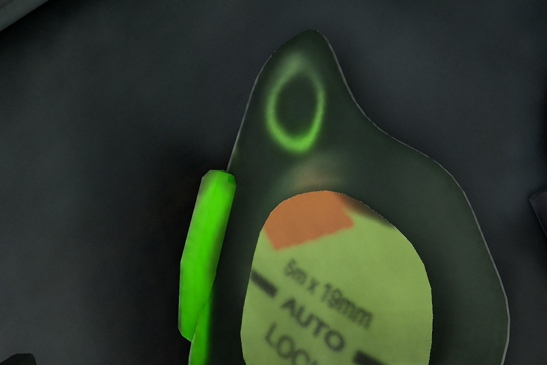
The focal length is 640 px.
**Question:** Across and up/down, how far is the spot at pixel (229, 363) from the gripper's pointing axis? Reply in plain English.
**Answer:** The alignment correction needed for the spot at pixel (229, 363) in the gripper's frame is 0.7in left and 0.6in down.

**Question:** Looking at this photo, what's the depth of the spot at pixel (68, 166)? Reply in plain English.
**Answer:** Along the camera's viewing axis, the spot at pixel (68, 166) is 7.3in out.

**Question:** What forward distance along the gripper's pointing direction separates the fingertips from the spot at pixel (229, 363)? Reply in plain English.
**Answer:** The fingertips would come level with the spot at pixel (229, 363) after a forward move of 0.7in.

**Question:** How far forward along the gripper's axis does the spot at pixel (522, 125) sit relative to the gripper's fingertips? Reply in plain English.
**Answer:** Moving straight along its axis, the tool tip reaches the level of the spot at pixel (522, 125) after 3.4in.

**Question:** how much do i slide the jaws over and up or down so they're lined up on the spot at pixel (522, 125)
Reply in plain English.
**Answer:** To point right at the spot at pixel (522, 125), I need to shift 2.3in right and 0.4in up.

